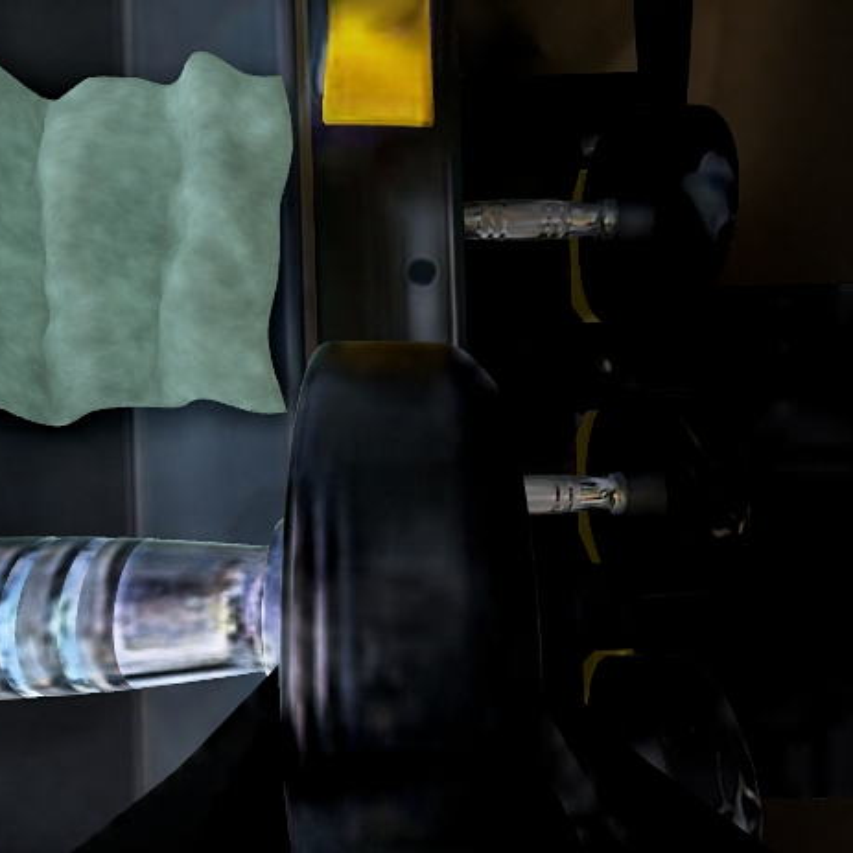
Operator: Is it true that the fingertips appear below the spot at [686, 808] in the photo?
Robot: no
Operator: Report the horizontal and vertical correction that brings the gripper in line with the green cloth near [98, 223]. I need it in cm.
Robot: 9.7 cm to the left and 6.8 cm up
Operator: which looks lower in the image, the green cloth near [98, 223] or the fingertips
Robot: the fingertips
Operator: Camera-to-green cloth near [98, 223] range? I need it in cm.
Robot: 19.4 cm
